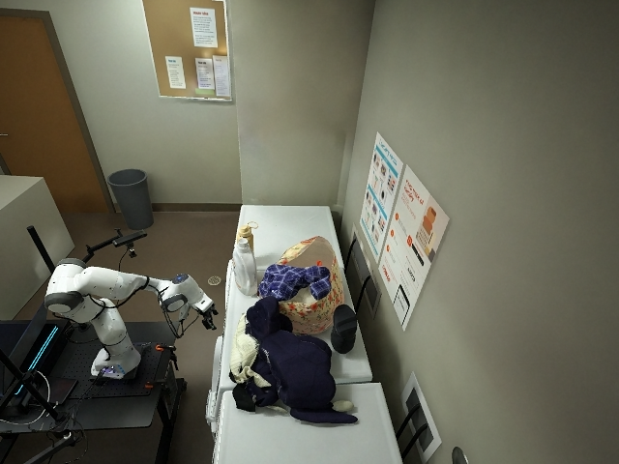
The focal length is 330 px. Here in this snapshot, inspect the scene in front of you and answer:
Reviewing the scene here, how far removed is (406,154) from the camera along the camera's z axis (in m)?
1.438

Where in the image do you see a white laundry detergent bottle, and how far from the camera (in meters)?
[243, 270], 1.659 meters

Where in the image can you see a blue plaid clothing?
(283, 289)

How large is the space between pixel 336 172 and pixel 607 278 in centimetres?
188.2

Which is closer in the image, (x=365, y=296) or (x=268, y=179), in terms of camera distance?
(x=365, y=296)

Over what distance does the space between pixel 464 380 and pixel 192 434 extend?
194.2 cm

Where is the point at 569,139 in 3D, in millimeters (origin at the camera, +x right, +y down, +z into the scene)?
(527, -187, 678)

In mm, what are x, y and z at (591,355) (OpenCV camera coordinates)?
(541, 237, 642)

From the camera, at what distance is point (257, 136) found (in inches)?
88.02

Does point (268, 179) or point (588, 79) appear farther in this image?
point (268, 179)

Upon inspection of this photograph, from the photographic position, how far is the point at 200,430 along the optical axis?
2.252 meters

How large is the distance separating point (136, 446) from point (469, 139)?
2.571 m

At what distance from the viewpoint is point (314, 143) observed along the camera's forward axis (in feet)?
7.406

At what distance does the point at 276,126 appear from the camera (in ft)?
7.185

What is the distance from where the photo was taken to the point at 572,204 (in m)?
0.675

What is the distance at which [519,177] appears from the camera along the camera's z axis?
2.658 ft

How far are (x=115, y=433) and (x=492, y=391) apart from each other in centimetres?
237.0

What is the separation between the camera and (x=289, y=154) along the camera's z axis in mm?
2306

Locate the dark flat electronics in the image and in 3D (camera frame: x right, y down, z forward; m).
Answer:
[58, 398], at (-1.192, 0.792, 1.587)

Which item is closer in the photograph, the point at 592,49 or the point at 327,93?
the point at 592,49
